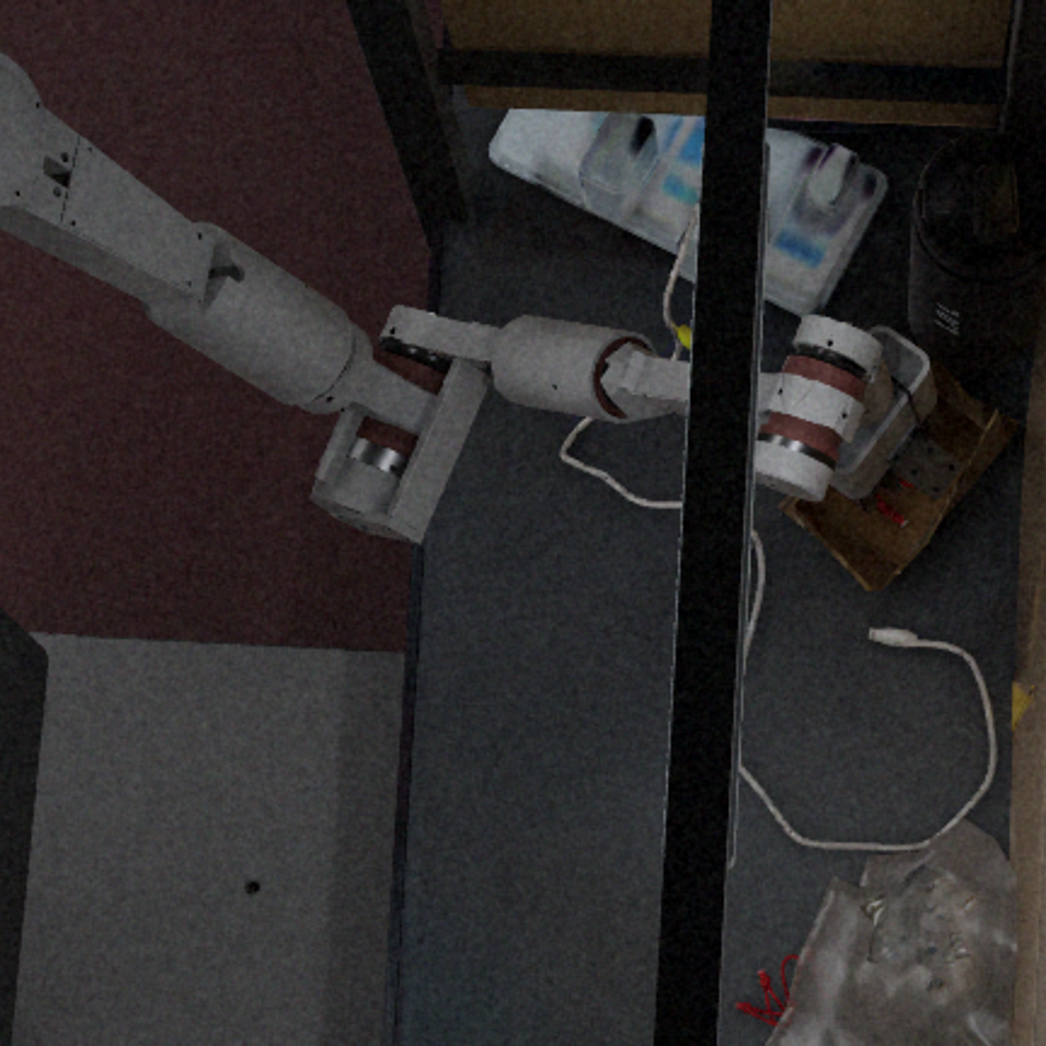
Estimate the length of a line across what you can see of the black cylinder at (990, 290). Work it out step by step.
Physical size ≈ 8.6 cm
Edges: (908, 282), (1043, 296)
Size in pixels = √((1043 - 908)² + (296 - 282)²) = 136 px
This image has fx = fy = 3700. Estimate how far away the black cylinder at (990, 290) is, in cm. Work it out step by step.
Distance from the camera = focal length × physical size / size in pixels = 3700 × 8.6 / 136 = 234.0 cm
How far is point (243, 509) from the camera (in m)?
3.243
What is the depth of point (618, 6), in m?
2.224
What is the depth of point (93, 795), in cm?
278.9
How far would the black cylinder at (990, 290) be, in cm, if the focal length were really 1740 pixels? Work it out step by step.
Distance from the camera = focal length × physical size / size in pixels = 1740 × 8.6 / 136 = 110.0 cm
